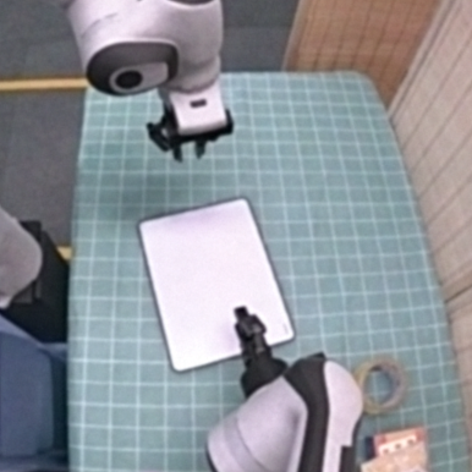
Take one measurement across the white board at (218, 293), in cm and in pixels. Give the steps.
Physical span ≈ 30.0 cm
Edge pixels: (196, 207), (235, 358)
Span in pixels = √((235 - 196)² + (358 - 207)²) = 156 px
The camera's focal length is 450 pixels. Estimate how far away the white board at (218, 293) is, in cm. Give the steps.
Distance from the camera = focal length × physical span / span in pixels = 450 × 30.0 / 156 = 86.5 cm
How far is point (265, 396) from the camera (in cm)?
42.0
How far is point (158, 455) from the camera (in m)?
0.669
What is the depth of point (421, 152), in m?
0.902
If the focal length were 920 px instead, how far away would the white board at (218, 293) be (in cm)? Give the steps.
Distance from the camera = focal length × physical span / span in pixels = 920 × 30.0 / 156 = 176.9 cm
